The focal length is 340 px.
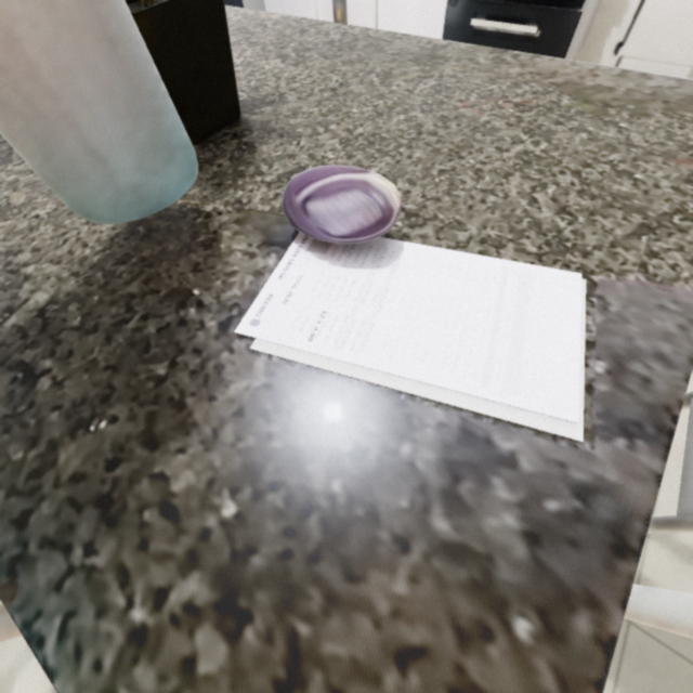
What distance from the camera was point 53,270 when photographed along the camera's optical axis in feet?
0.96

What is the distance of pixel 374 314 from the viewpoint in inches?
9.48

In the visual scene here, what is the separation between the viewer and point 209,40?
0.34 meters

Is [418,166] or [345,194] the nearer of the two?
[345,194]

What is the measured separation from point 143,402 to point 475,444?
20.5 centimetres

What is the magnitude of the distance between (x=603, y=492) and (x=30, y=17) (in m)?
0.36

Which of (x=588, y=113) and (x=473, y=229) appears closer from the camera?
(x=473, y=229)

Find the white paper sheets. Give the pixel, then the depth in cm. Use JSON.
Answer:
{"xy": [514, 306], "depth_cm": 23.7}

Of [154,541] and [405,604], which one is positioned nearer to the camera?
[405,604]

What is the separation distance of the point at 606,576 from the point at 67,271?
0.42 meters

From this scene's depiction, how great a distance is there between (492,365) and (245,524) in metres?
0.17

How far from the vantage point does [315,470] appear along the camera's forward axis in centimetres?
19.0

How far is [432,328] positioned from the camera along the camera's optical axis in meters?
0.23

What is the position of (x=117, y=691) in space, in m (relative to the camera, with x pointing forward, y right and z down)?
(0.146, -0.098, 0.147)

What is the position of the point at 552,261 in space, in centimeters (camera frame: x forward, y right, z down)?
(26.1, 15.7, -6.5)

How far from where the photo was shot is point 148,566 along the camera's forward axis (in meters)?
0.17

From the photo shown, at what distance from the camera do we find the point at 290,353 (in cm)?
23.0

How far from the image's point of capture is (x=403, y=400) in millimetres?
209

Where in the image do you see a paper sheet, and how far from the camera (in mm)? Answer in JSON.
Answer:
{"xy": [401, 383], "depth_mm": 212}
